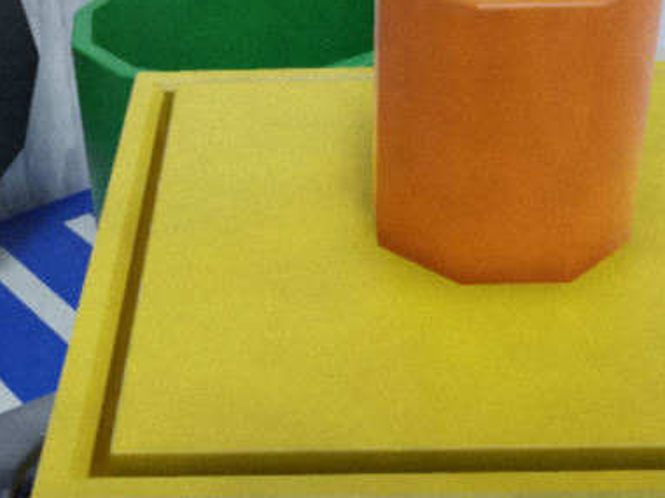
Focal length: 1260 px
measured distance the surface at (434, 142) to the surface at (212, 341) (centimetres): 1.7
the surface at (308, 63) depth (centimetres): 23.6
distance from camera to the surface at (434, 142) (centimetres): 7.4
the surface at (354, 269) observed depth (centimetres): 7.9
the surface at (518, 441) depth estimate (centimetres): 6.5
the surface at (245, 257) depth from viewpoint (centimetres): 8.0
